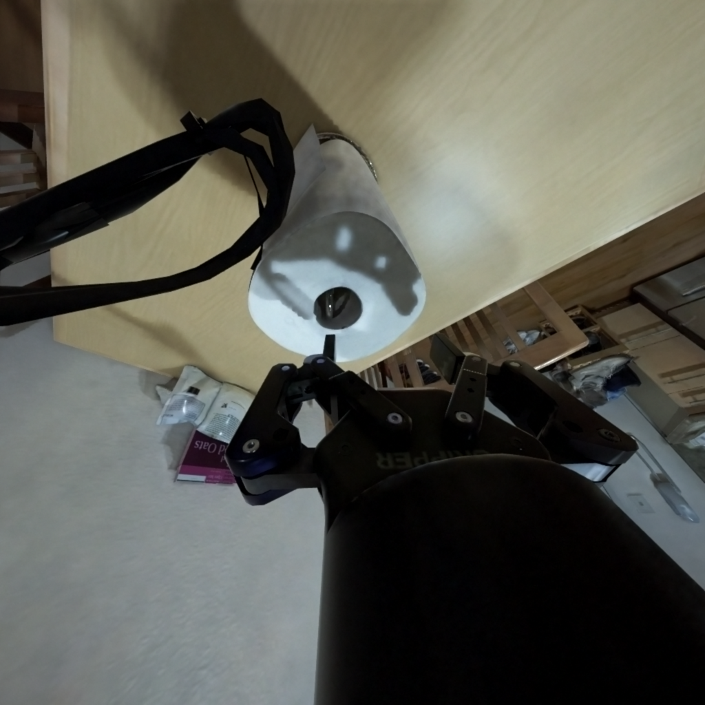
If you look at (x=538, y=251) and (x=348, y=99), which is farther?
(x=538, y=251)

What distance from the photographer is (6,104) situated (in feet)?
1.181

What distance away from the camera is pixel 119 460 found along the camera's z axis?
603mm

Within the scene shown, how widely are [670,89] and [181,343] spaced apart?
1.030 m

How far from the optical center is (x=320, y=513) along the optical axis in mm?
944

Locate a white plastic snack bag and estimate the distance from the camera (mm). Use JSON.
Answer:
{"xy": [184, 402], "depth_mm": 661}

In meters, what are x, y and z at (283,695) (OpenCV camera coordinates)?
(-0.203, 1.018, 0.622)

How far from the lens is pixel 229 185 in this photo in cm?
33.4

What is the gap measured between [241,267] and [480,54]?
1.516 feet

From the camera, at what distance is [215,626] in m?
0.589

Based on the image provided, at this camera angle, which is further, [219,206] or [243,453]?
[219,206]

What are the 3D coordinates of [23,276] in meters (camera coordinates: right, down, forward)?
(-0.992, -0.230, 0.633)

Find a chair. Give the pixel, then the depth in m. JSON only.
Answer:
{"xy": [549, 354], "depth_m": 0.564}

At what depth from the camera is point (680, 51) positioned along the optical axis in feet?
0.810

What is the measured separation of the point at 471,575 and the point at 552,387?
0.343 ft

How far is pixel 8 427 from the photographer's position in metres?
0.505

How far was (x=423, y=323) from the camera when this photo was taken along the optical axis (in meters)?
0.583

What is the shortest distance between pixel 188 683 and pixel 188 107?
3.872 ft
